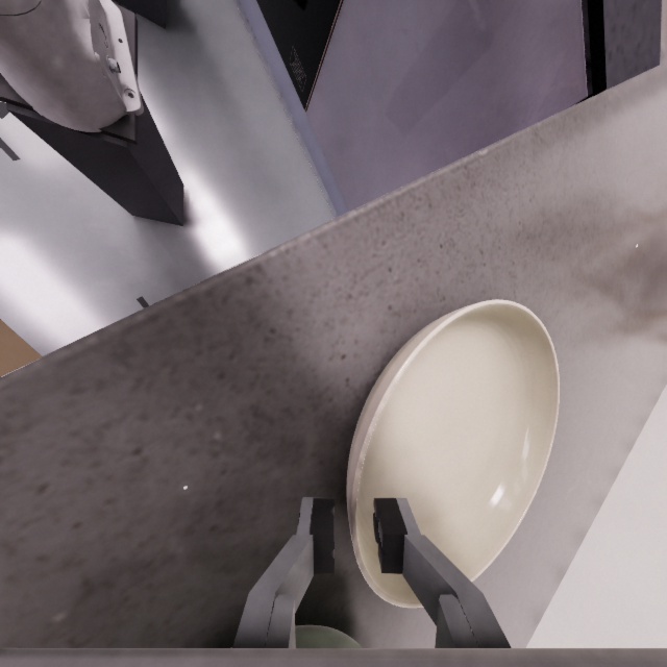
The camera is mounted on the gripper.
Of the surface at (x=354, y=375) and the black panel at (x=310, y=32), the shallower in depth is the surface at (x=354, y=375).
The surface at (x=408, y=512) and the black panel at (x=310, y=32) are 41.2 inches apart.
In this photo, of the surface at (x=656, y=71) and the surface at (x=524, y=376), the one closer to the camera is the surface at (x=524, y=376).
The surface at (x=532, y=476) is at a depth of 7.0 inches.
